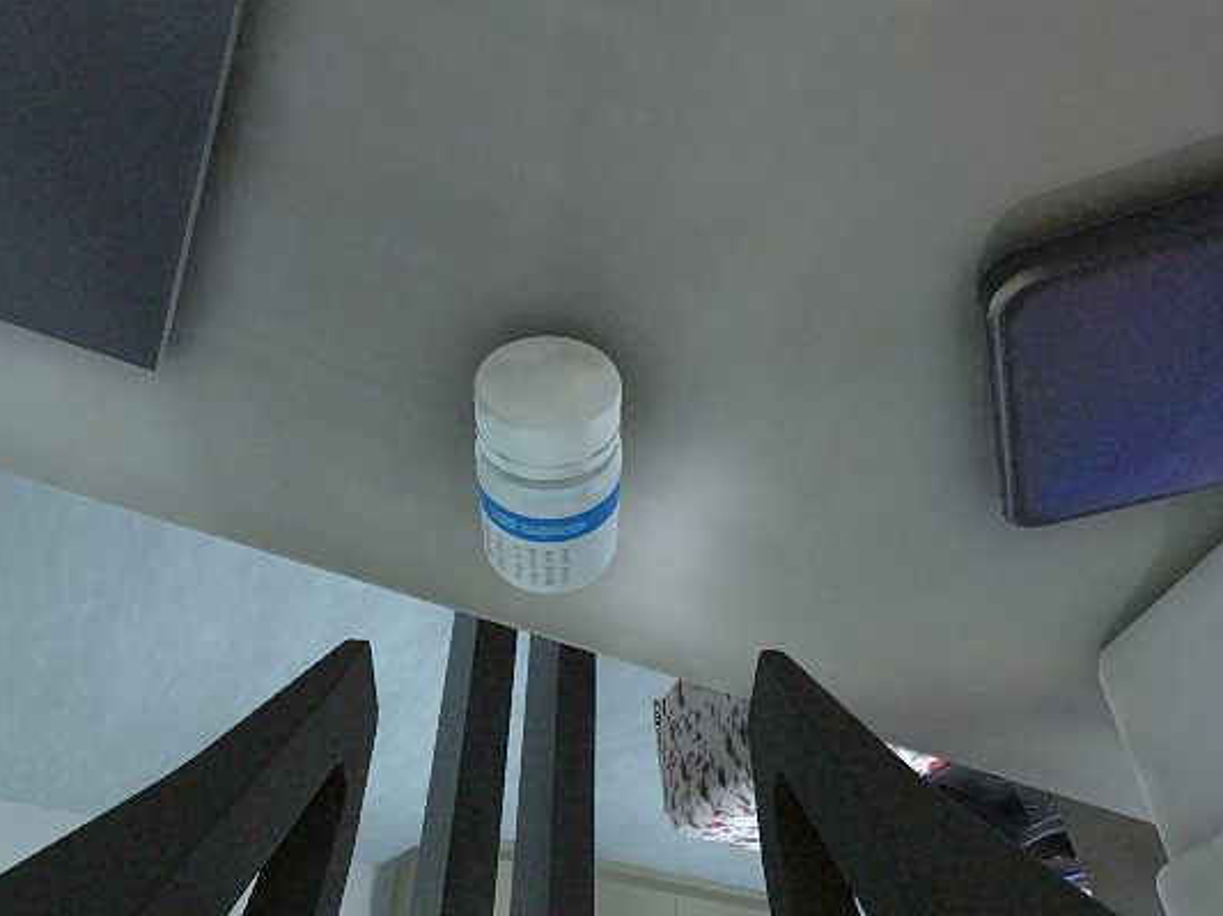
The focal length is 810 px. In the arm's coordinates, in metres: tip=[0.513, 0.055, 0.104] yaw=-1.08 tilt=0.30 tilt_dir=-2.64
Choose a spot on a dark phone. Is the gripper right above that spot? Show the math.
Dark phone: pixel (1217, 288)
Going straight down, the gripper lands at: (573, 436)
Gap right in the picture ≈ 0.110 m
Gap up in the picture ≈ 0.023 m
Picture right, in the arm's axes = (cos(yaw), sin(yaw)) = (cos(-1.08), sin(-1.08)) = (0.471, -0.882)
Picture up, in the arm's axes = (-sin(yaw), cos(yaw)) = (0.882, 0.471)
Move = gap right · picture right + gap up · picture up = 0.110 · (0.471, -0.882) + 0.023 · (0.882, 0.471) = (0.072, -0.086) m
Goal = tip + move = (0.513, 0.055) + (0.072, -0.086) = (0.585, -0.031) m
Distance to move = √(0.072² + (-0.086)²) = 0.112 m
Lined up (within 0.02 m)? 0.112 ≥ 0.02, so no
